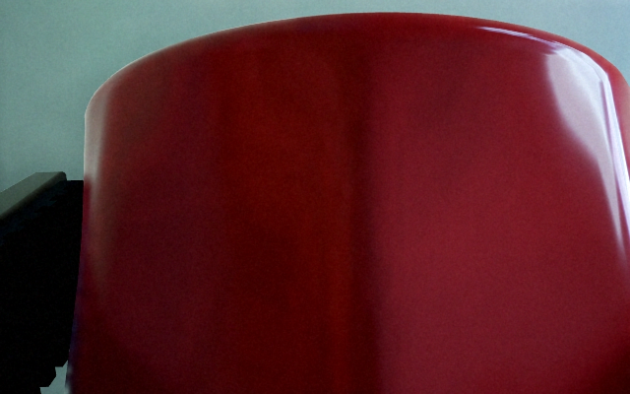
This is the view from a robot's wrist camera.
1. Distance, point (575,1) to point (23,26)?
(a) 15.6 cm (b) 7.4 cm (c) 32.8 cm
(a)
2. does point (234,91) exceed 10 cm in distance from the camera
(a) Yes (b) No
(b)
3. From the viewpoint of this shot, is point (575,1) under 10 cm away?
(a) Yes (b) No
(b)
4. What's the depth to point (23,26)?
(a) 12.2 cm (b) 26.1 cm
(a)
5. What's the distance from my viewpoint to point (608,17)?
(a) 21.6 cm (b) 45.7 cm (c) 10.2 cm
(a)
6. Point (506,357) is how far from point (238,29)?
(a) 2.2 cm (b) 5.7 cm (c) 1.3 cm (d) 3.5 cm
(d)
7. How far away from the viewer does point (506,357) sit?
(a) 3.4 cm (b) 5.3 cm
(b)
